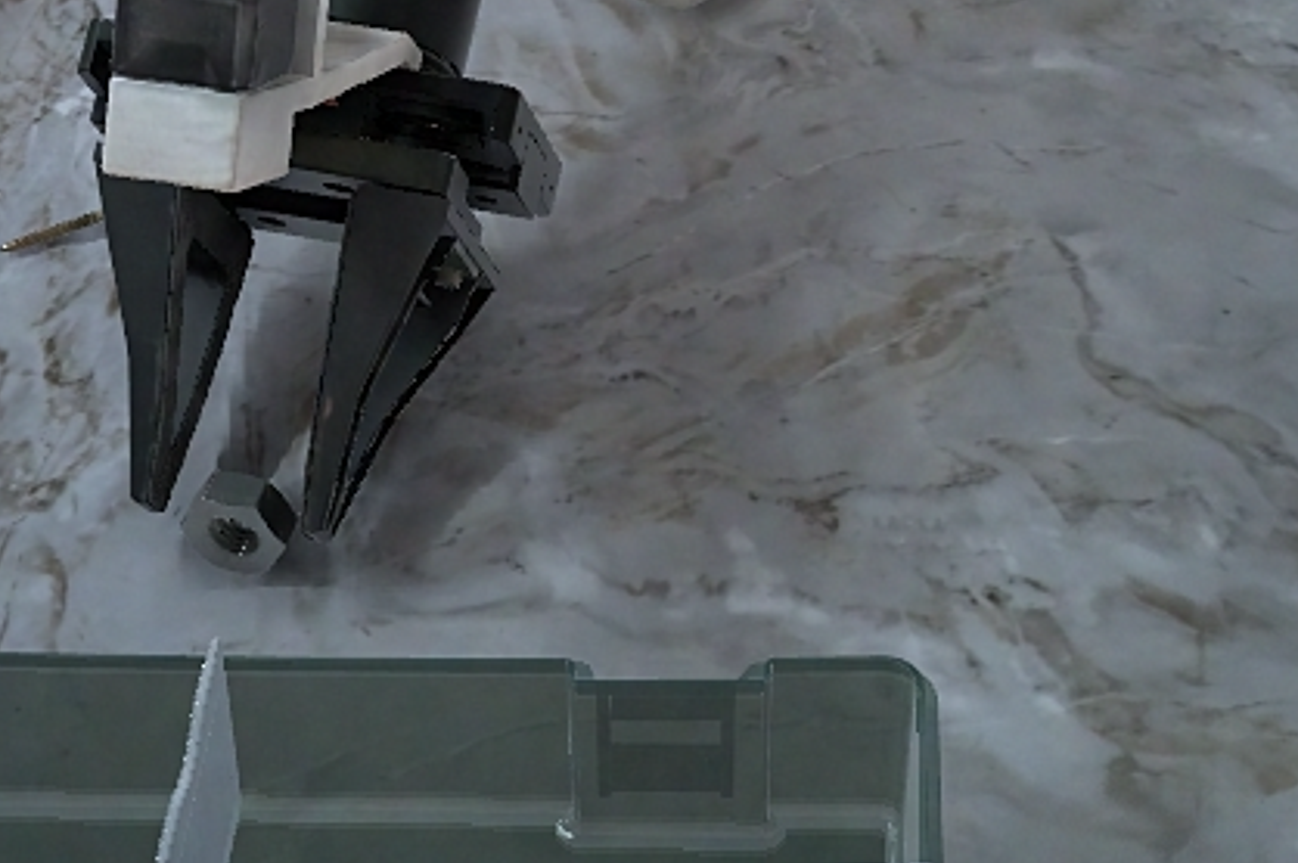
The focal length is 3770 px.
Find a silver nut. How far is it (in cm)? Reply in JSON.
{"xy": [231, 492], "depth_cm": 83.2}
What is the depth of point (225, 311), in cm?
87.2
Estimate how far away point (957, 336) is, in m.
0.900
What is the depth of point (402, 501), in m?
0.860
